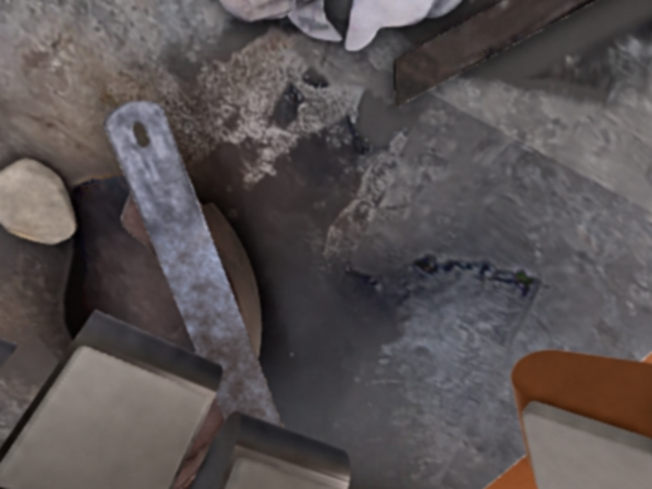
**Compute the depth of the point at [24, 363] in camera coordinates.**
28.2 cm from the camera.

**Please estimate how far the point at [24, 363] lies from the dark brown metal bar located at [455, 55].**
Just about 30.0 cm.

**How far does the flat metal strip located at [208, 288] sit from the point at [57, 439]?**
Approximately 14.2 cm.

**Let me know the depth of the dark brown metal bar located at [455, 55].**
I'd say 22.2 cm.

